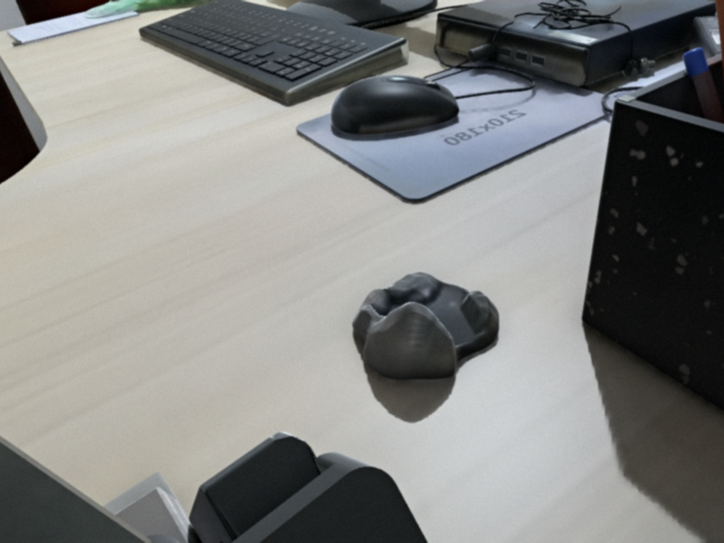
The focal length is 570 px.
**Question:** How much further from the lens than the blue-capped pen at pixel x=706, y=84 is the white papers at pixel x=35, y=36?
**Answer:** roughly 71.3 centimeters

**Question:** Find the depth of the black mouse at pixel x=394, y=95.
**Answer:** roughly 44.2 centimeters

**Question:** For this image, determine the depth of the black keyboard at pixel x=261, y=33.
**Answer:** roughly 69.9 centimeters

